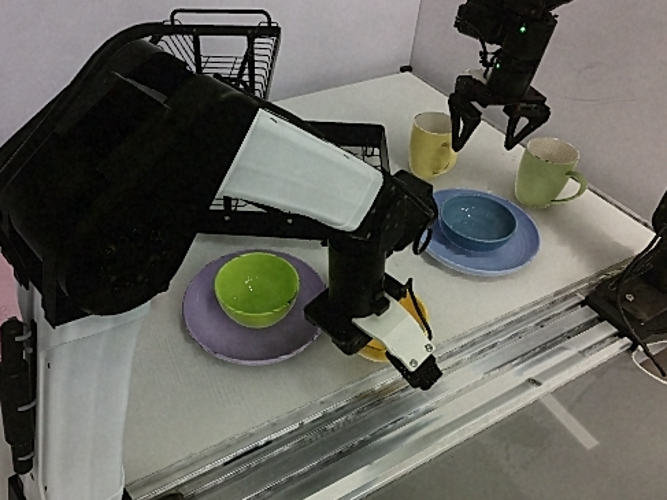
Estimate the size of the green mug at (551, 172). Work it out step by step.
Physical size ≈ 11.4 cm
Edges: (551, 137), (551, 203)
Size in the image = 203 - 137 = 66 px
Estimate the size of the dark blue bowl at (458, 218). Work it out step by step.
Physical size ≈ 12.0 cm
Edges: (439, 222), (517, 222)
Size in the image = 517 - 439 = 78 px
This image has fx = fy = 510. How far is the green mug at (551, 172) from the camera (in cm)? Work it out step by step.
Depth = focal length · physical size / size in the image = 510 · 11.4 / 66 = 88.1 cm
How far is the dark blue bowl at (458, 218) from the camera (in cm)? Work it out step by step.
Depth = focal length · physical size / size in the image = 510 · 12.0 / 78 = 78.5 cm
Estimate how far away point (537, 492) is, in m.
0.542
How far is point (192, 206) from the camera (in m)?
0.250
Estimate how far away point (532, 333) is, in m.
0.679
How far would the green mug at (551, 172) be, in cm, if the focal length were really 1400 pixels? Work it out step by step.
Depth = focal length · physical size / size in the image = 1400 · 11.4 / 66 = 241.8 cm
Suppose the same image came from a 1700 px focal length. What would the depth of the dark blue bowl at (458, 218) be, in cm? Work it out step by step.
Depth = focal length · physical size / size in the image = 1700 · 12.0 / 78 = 261.5 cm
